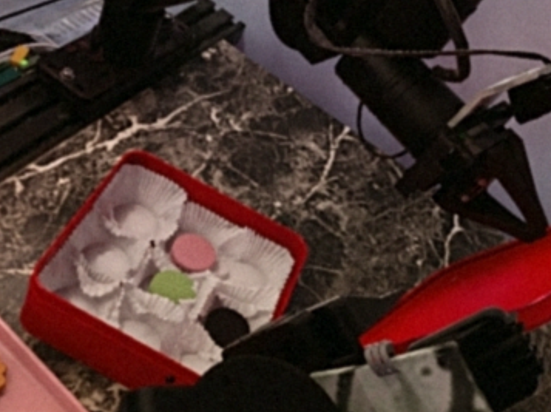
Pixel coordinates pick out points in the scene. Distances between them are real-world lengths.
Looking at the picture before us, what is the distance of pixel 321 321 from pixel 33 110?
0.487 meters

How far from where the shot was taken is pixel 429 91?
0.582 metres

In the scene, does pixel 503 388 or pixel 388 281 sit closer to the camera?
pixel 503 388

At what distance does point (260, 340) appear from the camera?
365 mm

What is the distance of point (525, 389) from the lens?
31.1 cm

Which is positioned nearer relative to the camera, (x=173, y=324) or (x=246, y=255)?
(x=173, y=324)

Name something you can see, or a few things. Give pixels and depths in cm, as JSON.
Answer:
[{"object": "red box", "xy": [101, 349], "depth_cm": 57.3}, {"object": "pink round cookie", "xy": [189, 256], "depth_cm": 68.0}]

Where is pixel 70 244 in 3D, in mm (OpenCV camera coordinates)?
(-166, 31, 616)

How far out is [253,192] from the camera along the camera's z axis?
2.599ft

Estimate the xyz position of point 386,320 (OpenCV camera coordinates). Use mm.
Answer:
(82, 84, 575)

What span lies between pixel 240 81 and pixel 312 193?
0.585 feet

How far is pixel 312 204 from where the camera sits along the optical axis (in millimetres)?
814

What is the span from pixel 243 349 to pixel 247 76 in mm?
588

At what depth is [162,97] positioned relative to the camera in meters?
0.834

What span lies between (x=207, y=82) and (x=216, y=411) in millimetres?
676

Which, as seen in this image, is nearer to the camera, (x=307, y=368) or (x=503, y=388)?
(x=503, y=388)

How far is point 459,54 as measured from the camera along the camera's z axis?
523 millimetres

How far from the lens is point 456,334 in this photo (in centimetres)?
31.6
